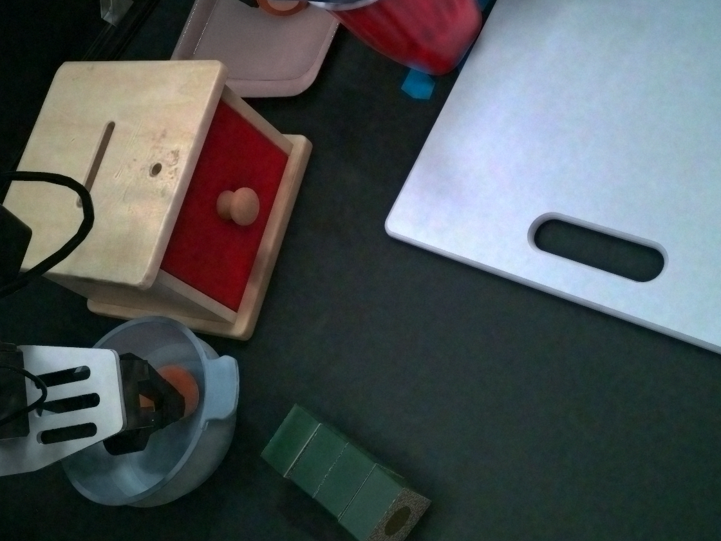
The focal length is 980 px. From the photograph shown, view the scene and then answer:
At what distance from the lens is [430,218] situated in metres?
0.613

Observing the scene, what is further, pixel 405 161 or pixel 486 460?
pixel 405 161

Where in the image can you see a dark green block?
(387, 527)

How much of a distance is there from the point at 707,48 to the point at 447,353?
0.230 meters

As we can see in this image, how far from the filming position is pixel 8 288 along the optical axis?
49.5 centimetres

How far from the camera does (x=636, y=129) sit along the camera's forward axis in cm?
56.7

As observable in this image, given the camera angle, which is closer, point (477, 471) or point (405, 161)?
point (477, 471)

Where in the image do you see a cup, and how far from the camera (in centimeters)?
[419,31], 60.2 centimeters

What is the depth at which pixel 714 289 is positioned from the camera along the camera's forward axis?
511mm

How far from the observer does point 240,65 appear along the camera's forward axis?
754 millimetres

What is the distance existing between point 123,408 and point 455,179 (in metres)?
0.250

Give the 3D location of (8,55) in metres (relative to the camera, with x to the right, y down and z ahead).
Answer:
(-0.282, -0.172, 0.789)

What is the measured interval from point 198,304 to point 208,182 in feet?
0.251

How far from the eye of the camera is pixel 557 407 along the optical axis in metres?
0.535

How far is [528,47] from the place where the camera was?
625 millimetres

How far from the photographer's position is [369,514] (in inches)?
20.51

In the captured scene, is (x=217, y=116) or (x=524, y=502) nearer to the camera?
(x=524, y=502)

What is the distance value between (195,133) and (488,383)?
22.7 cm

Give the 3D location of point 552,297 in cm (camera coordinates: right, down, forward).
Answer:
(11.0, 1.5, 56.1)
